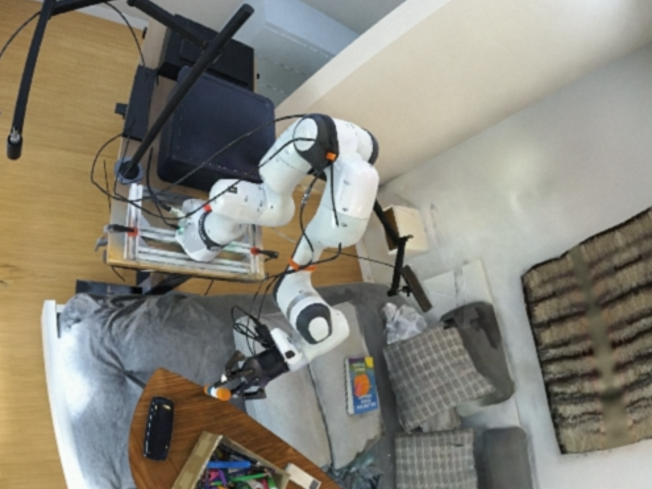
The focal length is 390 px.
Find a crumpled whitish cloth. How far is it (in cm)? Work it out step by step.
Pixel: (410, 322)
Edge pixels: (386, 323), (426, 321)
Span in pixels = √((426 − 386)² + (323 − 321)²) = 40 px
Physical span ≈ 23.6 cm
Distance = focal length × physical span / span in pixels = 390 × 23.6 / 40 = 230.1 cm
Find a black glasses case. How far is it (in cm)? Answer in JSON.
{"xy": [160, 448], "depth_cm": 73.0}
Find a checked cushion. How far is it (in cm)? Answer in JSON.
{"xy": [439, 479], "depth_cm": 175.9}
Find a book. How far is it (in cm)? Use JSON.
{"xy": [368, 398], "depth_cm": 155.2}
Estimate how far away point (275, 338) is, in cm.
84.2
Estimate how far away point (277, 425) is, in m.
1.313
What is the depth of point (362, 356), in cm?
164.8
